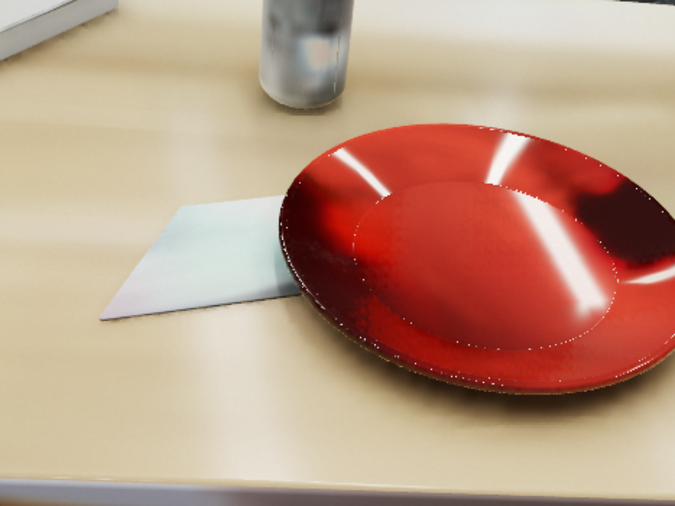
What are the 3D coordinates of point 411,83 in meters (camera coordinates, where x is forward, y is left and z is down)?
(0.825, -0.059, -0.135)

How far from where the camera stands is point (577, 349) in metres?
0.583

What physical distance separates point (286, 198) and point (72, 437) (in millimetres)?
205

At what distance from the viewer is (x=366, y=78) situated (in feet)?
2.702

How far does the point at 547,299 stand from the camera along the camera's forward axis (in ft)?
2.037

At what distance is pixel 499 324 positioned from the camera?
23.61 inches

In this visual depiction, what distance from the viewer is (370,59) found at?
2.785 feet

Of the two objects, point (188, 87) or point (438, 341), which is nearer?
point (438, 341)

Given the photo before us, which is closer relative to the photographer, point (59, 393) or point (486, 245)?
point (59, 393)

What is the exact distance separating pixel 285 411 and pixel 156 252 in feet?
0.475

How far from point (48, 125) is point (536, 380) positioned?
39.1 centimetres

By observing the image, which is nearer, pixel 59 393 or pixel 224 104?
pixel 59 393

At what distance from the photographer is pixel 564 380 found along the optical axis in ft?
1.778

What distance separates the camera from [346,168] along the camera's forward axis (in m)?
0.689

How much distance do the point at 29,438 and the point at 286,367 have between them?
0.447 ft

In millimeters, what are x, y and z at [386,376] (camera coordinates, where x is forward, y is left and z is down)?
(567, -27, 67)

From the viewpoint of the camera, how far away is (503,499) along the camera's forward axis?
0.513 m
